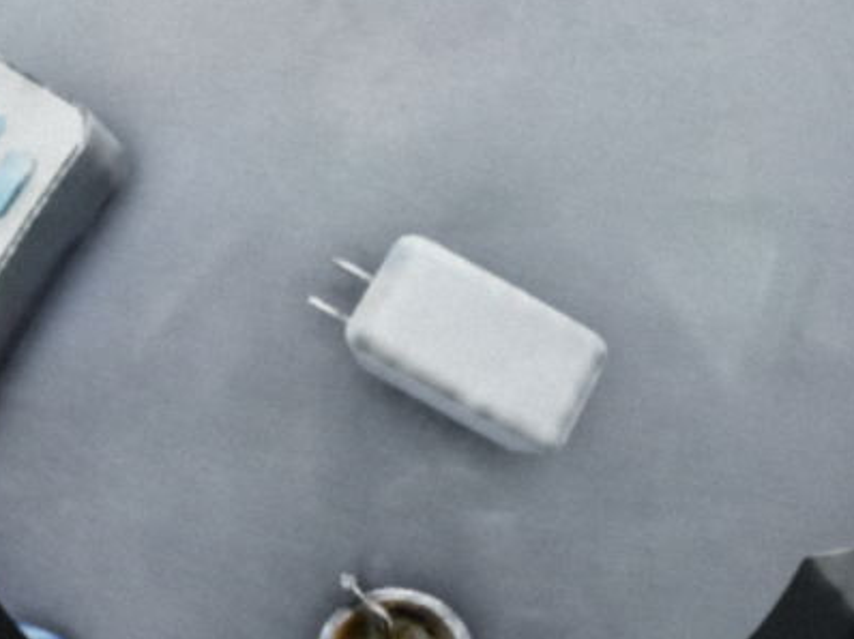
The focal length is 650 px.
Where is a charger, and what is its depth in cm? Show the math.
Position in the image: (535, 363)
Edge pixels: (369, 289), (581, 407)
Span in the image = √((581 - 369)² + (407 - 289)²) = 243 px
True span ≈ 5.3 cm
Depth = focal length · true span / span in the image = 650 · 5.3 / 243 = 14.2 cm
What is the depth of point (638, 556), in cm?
18.4
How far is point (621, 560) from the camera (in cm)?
18.3
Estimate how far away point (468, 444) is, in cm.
18.7
